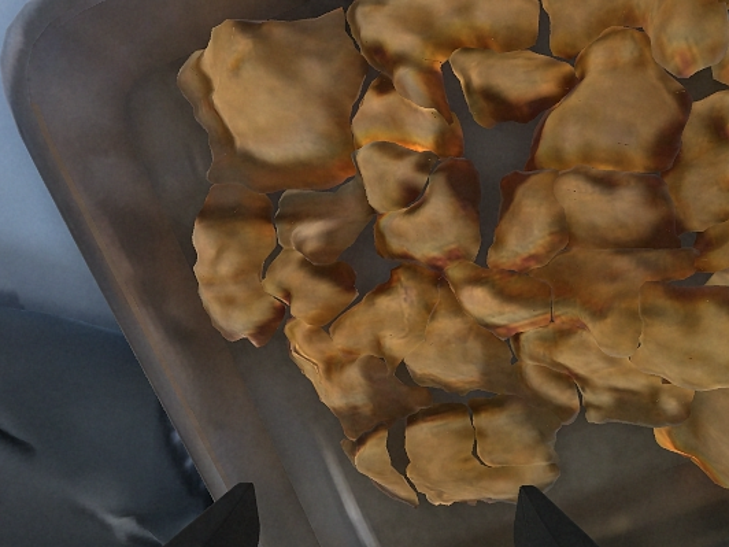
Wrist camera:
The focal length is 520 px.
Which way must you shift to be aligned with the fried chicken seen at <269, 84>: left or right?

left

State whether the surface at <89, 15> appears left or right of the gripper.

left

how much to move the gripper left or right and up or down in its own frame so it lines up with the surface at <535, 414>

51 mm right, 31 mm down

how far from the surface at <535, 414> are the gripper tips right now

96 mm

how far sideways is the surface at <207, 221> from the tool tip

58 mm left

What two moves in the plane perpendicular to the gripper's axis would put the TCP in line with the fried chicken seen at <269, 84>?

35 mm left, 76 mm up

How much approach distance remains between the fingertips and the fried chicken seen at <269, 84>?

87 mm

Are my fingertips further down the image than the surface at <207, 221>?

yes

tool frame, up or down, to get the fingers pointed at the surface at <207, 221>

up

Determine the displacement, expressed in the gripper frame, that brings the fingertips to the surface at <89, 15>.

84 mm left, 93 mm up, 89 mm forward

